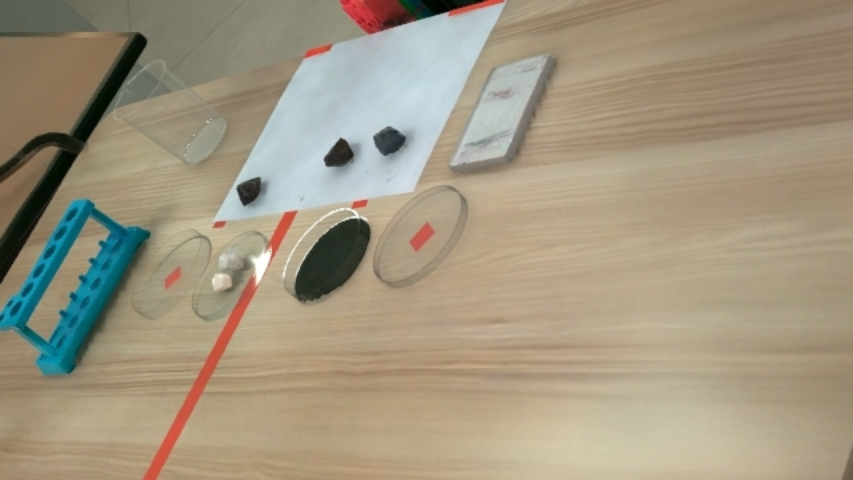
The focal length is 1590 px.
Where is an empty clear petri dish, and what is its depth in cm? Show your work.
Position in the image: (435, 223)
Opposite edges: (378, 279), (464, 193)
Span in pixels = √((464 − 378)² + (279 − 193)²) = 122 px
Real span ≈ 9.6 cm
Depth = focal length × real span ÷ span in pixels = 1590 × 9.6 ÷ 122 = 125.1 cm
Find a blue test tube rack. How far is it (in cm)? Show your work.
Position in the image: (120, 246)
Opposite edges: (34, 346), (107, 217)
Span in pixels = √((107 − 34)² + (346 − 217)²) = 148 px
Real span ≈ 15.0 cm
Depth = focal length × real span ÷ span in pixels = 1590 × 15.0 ÷ 148 = 161.1 cm
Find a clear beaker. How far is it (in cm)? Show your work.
Position in the image: (176, 120)
Opposite edges: (129, 80), (209, 155)
Span in pixels = √((209 − 129)² + (155 − 80)²) = 110 px
Real span ≈ 11.5 cm
Depth = focal length × real span ÷ span in pixels = 1590 × 11.5 ÷ 110 = 166.2 cm
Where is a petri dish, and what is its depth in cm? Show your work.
Position in the image: (316, 282)
Opposite edges: (294, 298), (360, 216)
Span in pixels = √((360 − 294)² + (298 − 216)²) = 105 px
Real span ≈ 8.5 cm
Depth = focal length × real span ÷ span in pixels = 1590 × 8.5 ÷ 105 = 128.7 cm
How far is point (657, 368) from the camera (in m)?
0.961
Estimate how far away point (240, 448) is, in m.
1.238
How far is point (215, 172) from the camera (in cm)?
158.4
